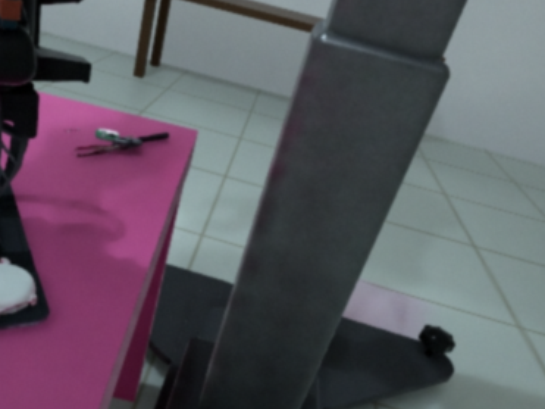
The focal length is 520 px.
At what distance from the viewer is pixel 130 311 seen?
0.32 metres

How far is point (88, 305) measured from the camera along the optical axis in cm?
31.7

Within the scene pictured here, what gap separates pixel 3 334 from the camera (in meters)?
0.27

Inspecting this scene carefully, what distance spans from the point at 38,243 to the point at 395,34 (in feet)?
1.09

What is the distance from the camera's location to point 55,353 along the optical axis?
0.898 feet

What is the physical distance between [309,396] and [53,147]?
1.656 feet

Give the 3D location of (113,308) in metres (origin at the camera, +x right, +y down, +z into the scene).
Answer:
(-0.103, 0.068, 0.321)

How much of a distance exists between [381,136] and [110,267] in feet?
0.86

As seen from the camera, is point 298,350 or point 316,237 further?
point 298,350

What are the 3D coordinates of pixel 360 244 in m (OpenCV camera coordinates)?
(0.084, 0.040, 0.522)

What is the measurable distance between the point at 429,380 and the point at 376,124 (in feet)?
2.29

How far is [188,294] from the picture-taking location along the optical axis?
1.01 metres

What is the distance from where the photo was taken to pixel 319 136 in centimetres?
47.8

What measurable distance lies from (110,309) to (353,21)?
0.998ft

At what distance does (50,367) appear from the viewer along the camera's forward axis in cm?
26.5

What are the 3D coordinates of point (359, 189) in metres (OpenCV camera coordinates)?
(0.078, -0.014, 0.497)

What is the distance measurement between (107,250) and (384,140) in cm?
25.9

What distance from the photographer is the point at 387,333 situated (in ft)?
3.60

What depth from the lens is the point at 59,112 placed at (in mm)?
589
